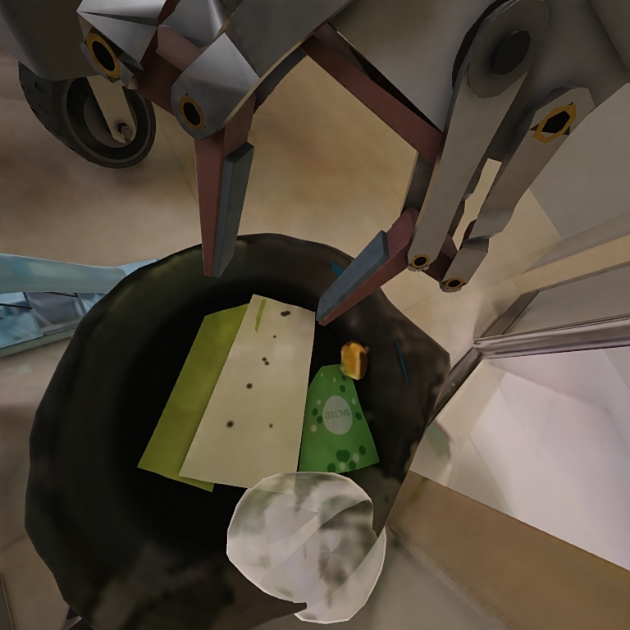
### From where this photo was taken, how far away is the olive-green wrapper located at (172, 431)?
13.8 cm

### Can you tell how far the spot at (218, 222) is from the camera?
7.8 cm

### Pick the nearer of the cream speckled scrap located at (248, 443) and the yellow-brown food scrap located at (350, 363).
the cream speckled scrap

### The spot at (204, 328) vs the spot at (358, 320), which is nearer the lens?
the spot at (204, 328)

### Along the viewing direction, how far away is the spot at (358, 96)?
4.4 cm

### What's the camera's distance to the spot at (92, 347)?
11.8 cm

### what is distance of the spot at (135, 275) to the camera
13.5 cm

